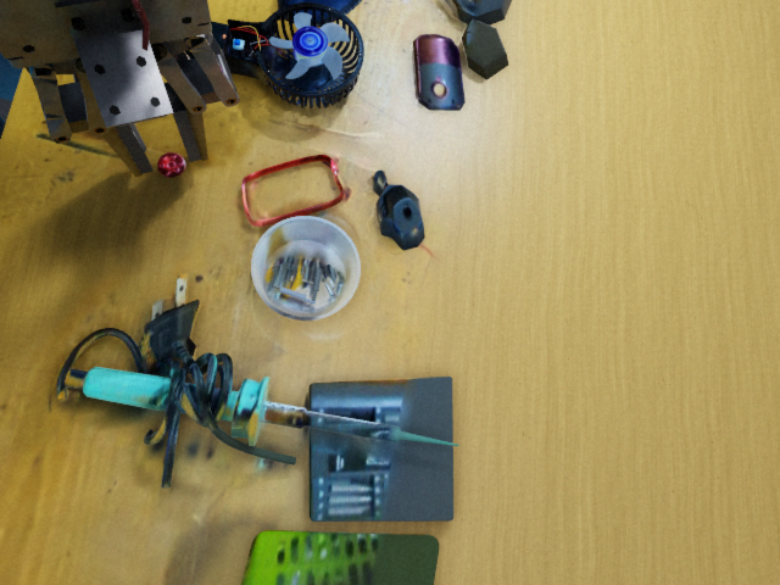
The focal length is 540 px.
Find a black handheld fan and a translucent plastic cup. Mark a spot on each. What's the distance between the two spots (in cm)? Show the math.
Black handheld fan: pixel (239, 42), depth ~ 38.1 cm
Translucent plastic cup: pixel (302, 249), depth ~ 37.5 cm
Offset across the image ~ 15.3 cm
Depth offset = 38.1 - 37.5 = 0.6 cm
Straight-line distance = sqrt(offset across the image**2 + depth offset**2) = sqrt(15.3**2 + 0.6**2) = 15.3 cm
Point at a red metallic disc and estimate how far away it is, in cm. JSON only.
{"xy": [165, 163], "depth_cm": 37.1}
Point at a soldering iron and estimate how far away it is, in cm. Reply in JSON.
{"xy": [196, 374], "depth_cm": 30.8}
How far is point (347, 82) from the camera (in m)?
0.377
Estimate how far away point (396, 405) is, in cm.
35.5
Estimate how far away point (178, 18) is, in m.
0.225
